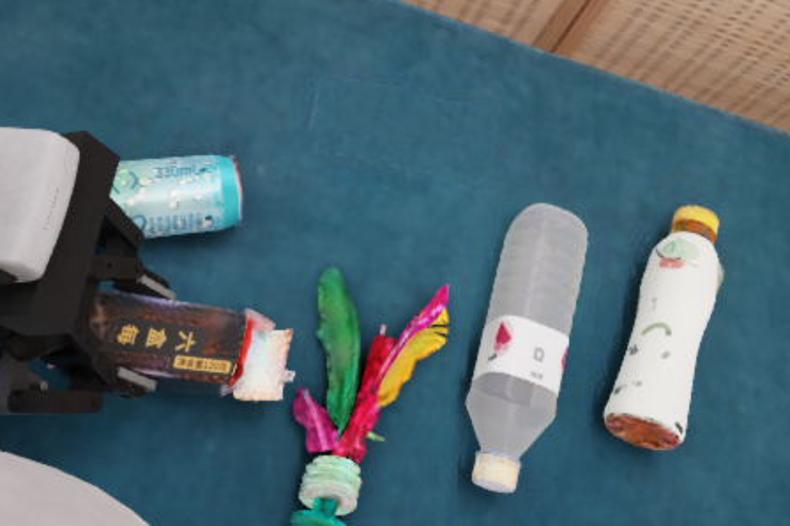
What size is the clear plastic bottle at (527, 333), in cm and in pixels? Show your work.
Real size: about 20.4 cm
Opposite edges: (499, 455), (558, 206)
Size in the image = sqrt((558 - 499)^2 + (455 - 206)^2) = 256 px
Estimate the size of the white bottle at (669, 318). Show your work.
Real size: about 20.3 cm
Opposite edges: (639, 446), (693, 221)
Size in the image = sqrt((693 - 639)^2 + (446 - 221)^2) = 231 px
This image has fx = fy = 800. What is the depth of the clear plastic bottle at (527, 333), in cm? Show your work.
Depth = focal length * real size / size in the image = 800 * 20.4 / 256 = 63.7 cm
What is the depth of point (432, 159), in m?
0.715
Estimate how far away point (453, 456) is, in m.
0.608
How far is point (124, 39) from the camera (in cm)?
66.7
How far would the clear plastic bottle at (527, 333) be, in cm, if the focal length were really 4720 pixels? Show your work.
Depth = focal length * real size / size in the image = 4720 * 20.4 / 256 = 376.1 cm
